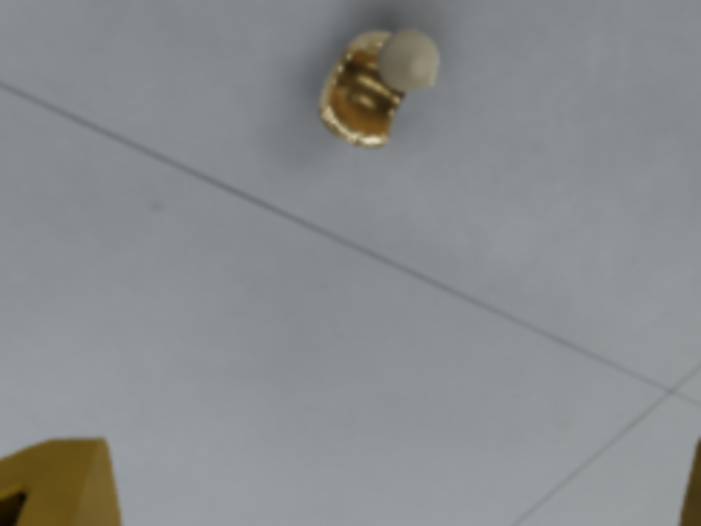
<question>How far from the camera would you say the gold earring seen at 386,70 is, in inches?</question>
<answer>6.0in</answer>
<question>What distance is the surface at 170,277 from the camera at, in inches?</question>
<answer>7.3in</answer>
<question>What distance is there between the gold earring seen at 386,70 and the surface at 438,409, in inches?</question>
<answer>2.6in</answer>
